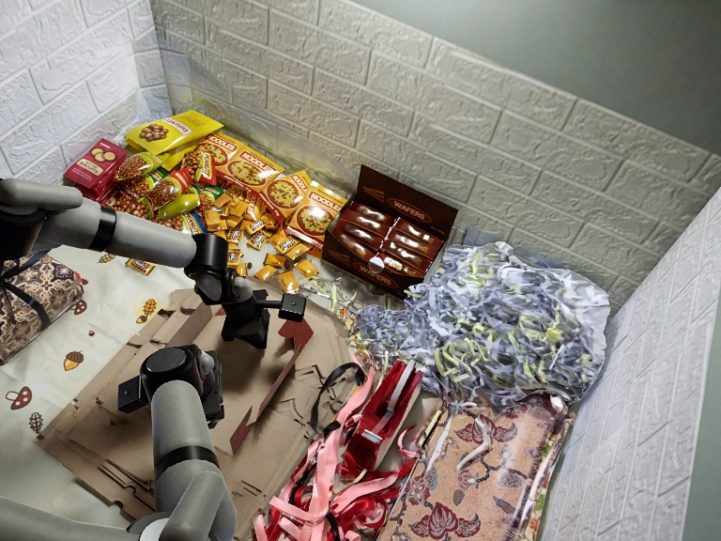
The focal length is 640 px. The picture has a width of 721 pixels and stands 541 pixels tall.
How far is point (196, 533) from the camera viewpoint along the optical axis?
50.3 centimetres

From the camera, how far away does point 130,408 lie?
2.963 ft

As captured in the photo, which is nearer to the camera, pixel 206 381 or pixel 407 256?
pixel 206 381

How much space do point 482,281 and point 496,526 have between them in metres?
0.435

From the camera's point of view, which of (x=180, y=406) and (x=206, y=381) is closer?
(x=180, y=406)

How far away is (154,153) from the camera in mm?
1310

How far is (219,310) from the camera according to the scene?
3.993 feet

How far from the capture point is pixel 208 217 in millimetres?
1325

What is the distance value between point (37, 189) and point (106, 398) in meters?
0.440

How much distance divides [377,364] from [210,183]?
1.721 ft

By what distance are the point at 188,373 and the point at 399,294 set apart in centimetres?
61.9

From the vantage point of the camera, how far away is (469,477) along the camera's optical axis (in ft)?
3.578

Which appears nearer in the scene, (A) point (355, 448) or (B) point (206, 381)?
(B) point (206, 381)

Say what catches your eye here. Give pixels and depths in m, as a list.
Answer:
- flat cardboard (251, 472): 1.044 m

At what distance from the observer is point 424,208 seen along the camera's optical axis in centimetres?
127.6

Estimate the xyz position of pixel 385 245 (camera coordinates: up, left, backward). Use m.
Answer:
(0.050, -0.050, -1.290)

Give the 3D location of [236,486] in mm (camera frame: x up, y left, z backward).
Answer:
(-347, 200, -1030)

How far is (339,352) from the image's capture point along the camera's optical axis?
120.3 centimetres
